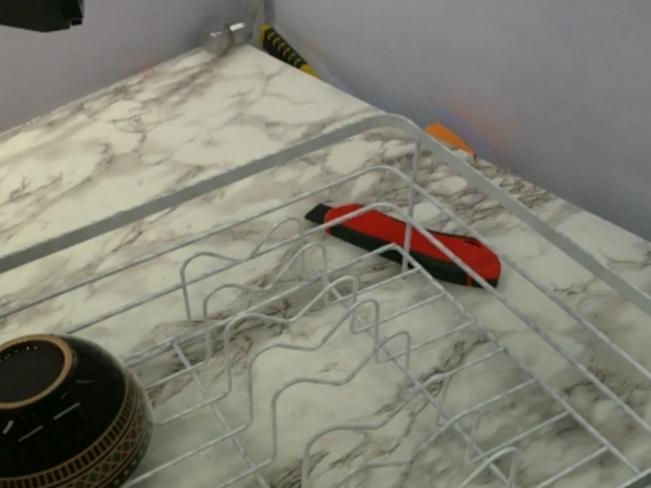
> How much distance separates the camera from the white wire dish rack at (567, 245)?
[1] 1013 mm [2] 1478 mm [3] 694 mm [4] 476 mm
4
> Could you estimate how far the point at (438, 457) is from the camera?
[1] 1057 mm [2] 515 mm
2
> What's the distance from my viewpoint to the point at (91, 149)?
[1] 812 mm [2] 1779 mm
1
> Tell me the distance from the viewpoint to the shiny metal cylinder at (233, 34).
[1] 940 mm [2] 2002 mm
1
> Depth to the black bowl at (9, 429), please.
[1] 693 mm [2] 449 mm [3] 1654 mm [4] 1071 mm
2
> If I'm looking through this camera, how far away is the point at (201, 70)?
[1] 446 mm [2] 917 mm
2
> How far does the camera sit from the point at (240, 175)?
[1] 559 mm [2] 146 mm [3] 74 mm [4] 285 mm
1
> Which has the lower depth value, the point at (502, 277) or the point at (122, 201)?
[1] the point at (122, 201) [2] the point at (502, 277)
2
